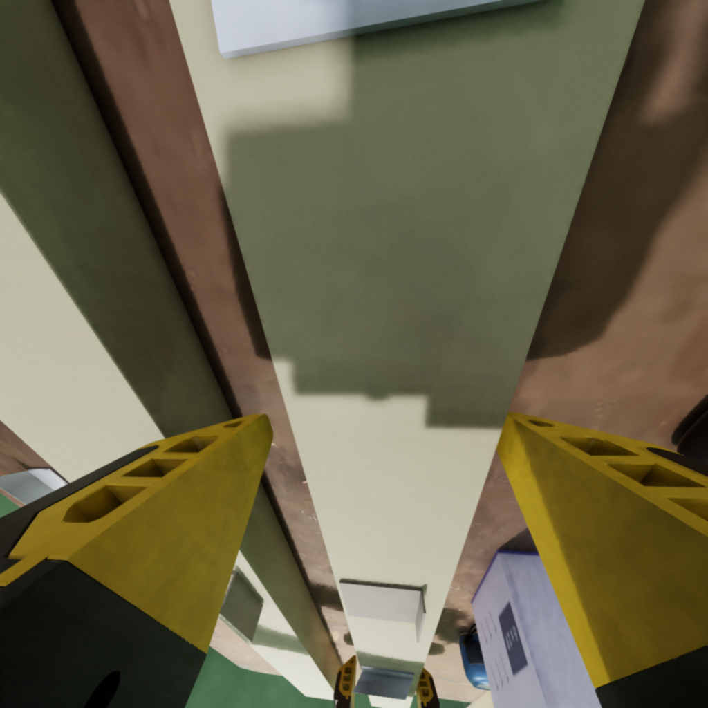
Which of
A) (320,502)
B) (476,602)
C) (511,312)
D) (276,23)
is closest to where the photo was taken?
(276,23)

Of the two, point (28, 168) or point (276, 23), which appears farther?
point (28, 168)

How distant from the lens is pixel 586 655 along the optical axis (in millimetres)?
55

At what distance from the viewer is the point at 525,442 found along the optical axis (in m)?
0.072

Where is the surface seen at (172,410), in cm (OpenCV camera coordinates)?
(-8.0, 2.5, 9.9)

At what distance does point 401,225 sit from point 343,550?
0.166 meters

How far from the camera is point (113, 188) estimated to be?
0.257 ft

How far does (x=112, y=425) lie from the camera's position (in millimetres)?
94

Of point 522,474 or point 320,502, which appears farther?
point 320,502

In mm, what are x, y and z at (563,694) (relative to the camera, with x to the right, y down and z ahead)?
(120, 196, 129)

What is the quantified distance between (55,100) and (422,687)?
0.652 meters

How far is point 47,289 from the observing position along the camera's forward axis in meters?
0.066

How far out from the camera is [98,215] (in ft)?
0.242

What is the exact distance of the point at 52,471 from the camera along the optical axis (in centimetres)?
19.0

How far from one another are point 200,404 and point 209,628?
82 millimetres

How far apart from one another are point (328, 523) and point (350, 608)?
0.121 m

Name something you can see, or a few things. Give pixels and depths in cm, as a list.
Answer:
- bracket [374, 600]: 16.0 cm
- cream profile [372, 137]: 4.4 cm

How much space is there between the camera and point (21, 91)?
58 mm
